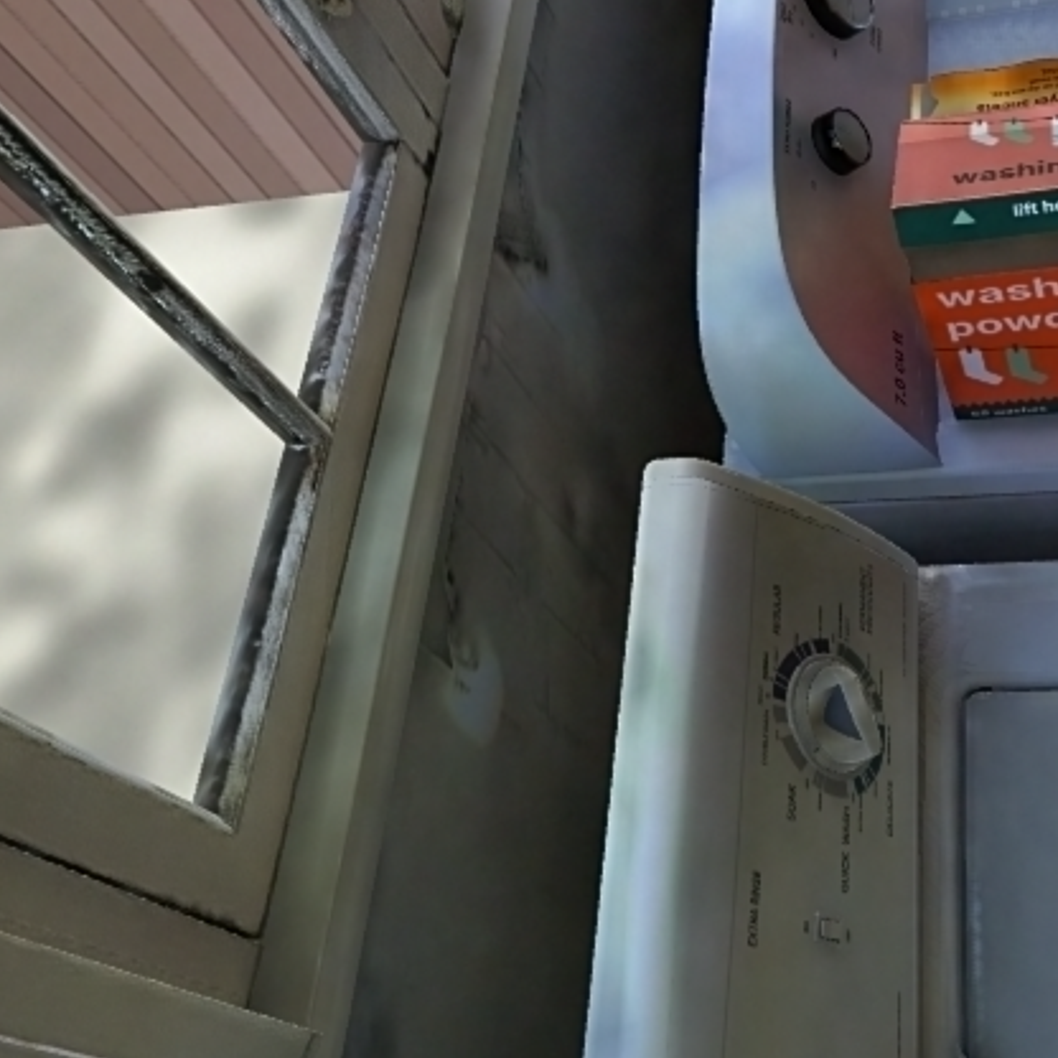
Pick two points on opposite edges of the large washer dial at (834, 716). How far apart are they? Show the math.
Actual size ≈ 6.4 cm
Endpoints: (821, 661), (848, 770)
Apparent size = √((848 − 821)² + (770 − 661)²) = 112 px
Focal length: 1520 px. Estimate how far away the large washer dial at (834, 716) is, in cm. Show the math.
Depth = focal length × actual size / apparent size = 1520 × 6.4 / 112 = 86.9 cm
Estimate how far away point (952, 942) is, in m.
0.909
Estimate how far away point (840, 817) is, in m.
0.879
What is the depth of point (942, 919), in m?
0.915
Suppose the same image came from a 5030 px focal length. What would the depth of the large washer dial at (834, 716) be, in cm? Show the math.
Depth = focal length × actual size / apparent size = 5030 × 6.4 / 112 = 287.4 cm
